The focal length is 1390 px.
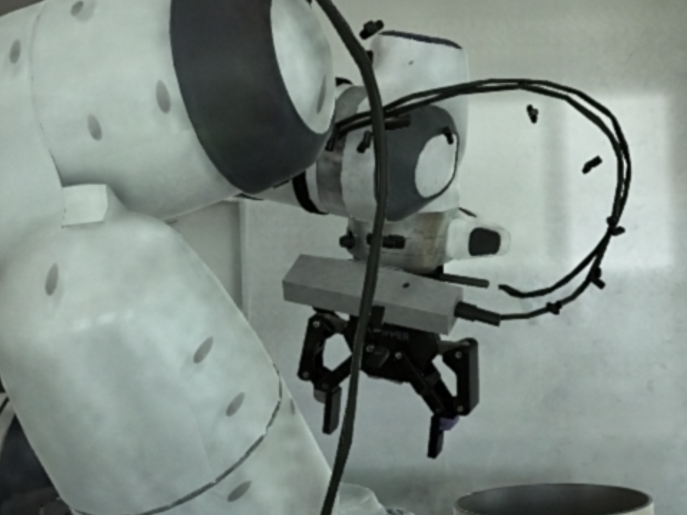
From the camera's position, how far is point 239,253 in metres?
1.802

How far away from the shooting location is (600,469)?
1690 mm

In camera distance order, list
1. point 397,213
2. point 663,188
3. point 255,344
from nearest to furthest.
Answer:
point 255,344 < point 397,213 < point 663,188

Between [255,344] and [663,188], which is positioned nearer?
[255,344]

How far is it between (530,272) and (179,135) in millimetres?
1162

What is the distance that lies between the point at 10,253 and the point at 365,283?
15.1cm

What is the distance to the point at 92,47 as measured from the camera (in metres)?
0.587

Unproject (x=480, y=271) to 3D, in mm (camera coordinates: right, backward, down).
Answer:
(169, -1717, 17)

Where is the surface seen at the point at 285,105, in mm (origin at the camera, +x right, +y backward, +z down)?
(-24, -581, -63)

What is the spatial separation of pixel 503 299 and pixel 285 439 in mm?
1113

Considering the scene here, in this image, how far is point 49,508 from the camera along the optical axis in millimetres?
1651

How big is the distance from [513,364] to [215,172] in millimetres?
1156

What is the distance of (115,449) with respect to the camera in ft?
1.895

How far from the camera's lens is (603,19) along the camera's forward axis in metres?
1.685

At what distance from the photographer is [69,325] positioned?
0.558m

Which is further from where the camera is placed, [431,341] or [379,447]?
[379,447]

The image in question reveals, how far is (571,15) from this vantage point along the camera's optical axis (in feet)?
5.553

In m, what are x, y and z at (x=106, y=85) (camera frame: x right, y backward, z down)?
(-0.097, -0.582, -0.071)

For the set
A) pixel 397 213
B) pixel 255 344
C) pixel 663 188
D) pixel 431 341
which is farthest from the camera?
pixel 663 188

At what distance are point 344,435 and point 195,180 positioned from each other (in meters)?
0.126

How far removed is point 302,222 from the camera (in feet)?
5.774

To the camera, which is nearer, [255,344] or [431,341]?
[255,344]

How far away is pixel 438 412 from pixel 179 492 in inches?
21.99
